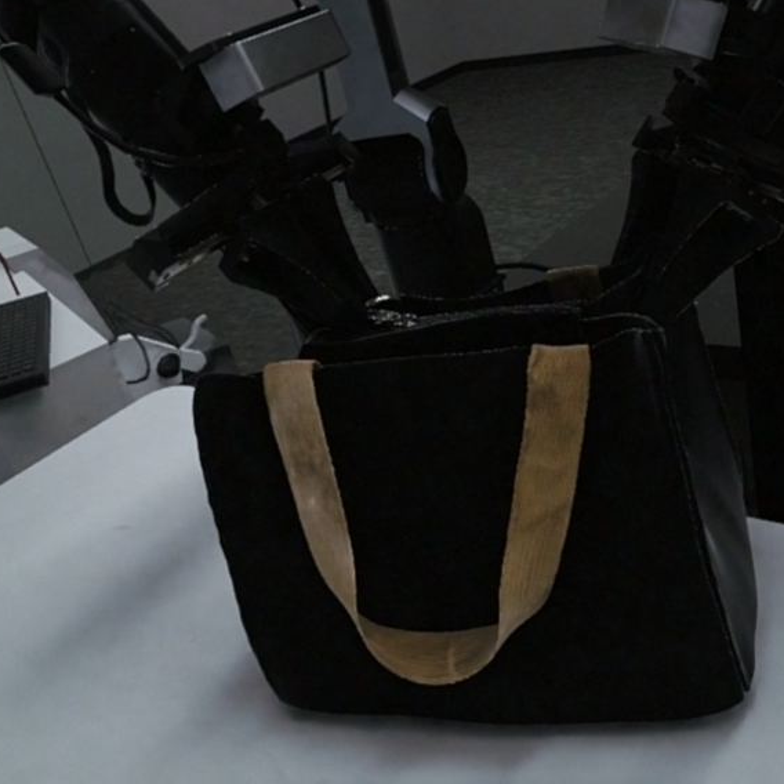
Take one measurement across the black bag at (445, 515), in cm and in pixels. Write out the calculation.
Real size ≈ 27.8 cm
Edges: (223, 554), (741, 464)
Size in pixels = √((741 - 223)² + (554 - 464)²) = 526 px
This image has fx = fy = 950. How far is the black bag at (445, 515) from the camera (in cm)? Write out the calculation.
Depth = focal length × real size / size in pixels = 950 × 27.8 / 526 = 50.2 cm
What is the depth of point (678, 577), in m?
0.411
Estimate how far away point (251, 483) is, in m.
0.449
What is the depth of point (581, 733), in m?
0.453
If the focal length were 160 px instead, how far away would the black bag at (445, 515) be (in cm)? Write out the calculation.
Depth = focal length × real size / size in pixels = 160 × 27.8 / 526 = 8.5 cm
